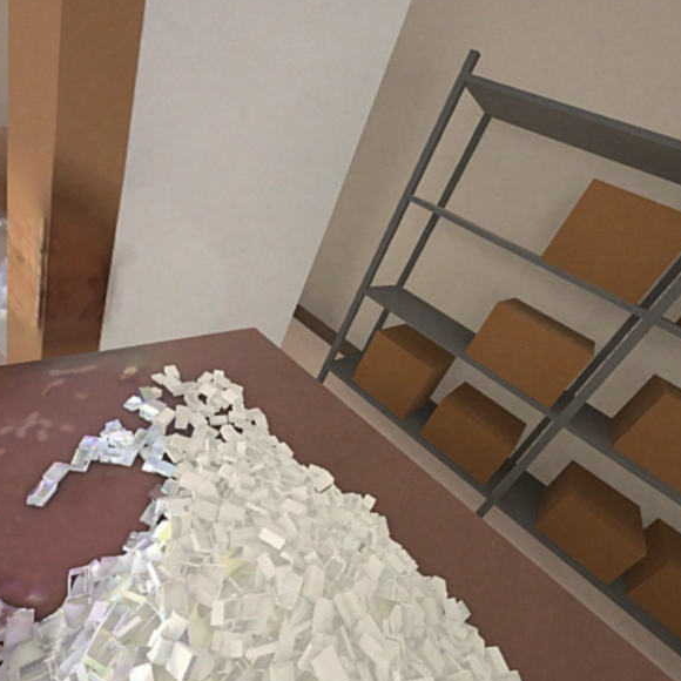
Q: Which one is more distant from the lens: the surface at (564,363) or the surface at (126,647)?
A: The surface at (564,363)
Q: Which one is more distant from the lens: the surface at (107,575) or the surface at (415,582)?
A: The surface at (415,582)
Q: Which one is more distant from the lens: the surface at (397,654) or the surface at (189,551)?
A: The surface at (189,551)
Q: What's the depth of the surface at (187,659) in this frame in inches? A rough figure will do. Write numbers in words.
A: Eleven inches
